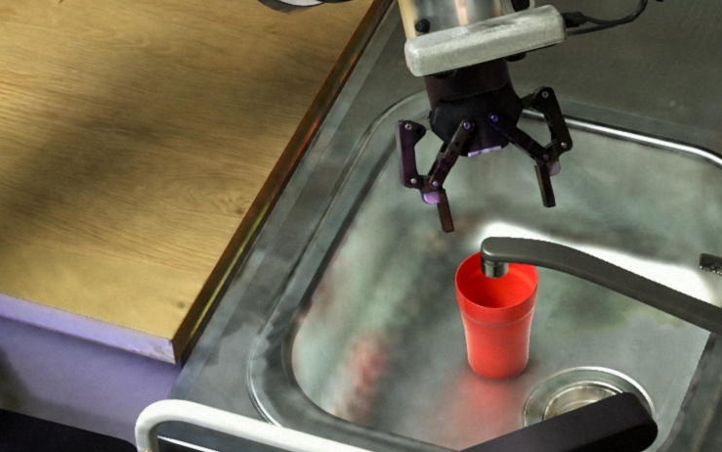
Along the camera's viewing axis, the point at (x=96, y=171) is 8.3 ft out.
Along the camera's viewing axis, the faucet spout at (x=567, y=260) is 7.5 ft out.
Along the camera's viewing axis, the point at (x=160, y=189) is 8.3 ft out.
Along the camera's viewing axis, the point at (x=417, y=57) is 7.7 ft out.
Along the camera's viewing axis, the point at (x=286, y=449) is 7.4 ft out.
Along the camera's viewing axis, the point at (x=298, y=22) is 8.7 ft out.
